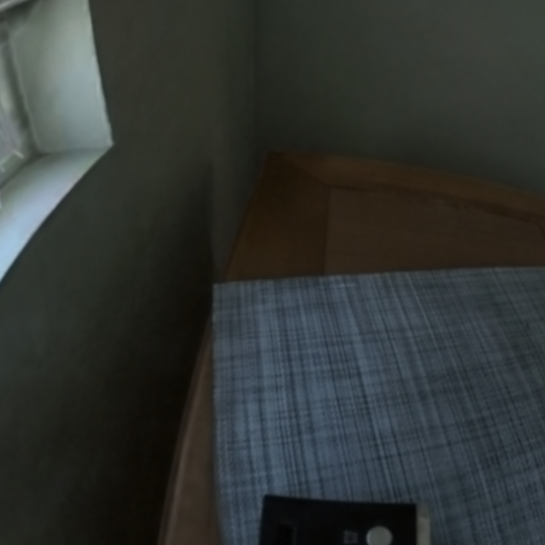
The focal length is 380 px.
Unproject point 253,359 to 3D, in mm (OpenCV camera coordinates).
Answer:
(-13, 57, 247)

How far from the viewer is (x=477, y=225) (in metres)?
0.366

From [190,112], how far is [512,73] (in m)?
0.556

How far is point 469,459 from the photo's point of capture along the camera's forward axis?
0.191 meters

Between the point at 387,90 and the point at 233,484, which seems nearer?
the point at 233,484

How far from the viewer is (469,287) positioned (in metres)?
0.296

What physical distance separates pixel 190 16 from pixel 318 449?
16.13 inches

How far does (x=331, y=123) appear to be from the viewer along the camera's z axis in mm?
684

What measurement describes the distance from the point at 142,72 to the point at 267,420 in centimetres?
28.2

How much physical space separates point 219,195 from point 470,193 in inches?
13.42

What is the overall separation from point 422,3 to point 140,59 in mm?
491

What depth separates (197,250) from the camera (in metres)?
0.477

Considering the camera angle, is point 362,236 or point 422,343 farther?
point 362,236

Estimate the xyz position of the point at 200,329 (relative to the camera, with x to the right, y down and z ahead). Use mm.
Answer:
(-100, 77, 513)

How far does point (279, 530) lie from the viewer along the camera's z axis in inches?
4.68

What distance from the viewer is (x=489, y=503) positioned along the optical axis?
0.551 feet

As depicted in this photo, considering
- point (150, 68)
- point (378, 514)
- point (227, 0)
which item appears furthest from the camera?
point (227, 0)

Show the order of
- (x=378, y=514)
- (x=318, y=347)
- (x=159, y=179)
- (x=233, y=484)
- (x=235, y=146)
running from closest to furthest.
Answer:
(x=378, y=514), (x=233, y=484), (x=318, y=347), (x=159, y=179), (x=235, y=146)

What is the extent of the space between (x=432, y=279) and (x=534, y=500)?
19.6cm

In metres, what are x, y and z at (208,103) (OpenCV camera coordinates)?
(-0.084, -0.212, 0.439)

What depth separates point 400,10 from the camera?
507 mm

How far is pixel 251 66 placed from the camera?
61.5cm

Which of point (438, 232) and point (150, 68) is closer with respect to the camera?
point (150, 68)
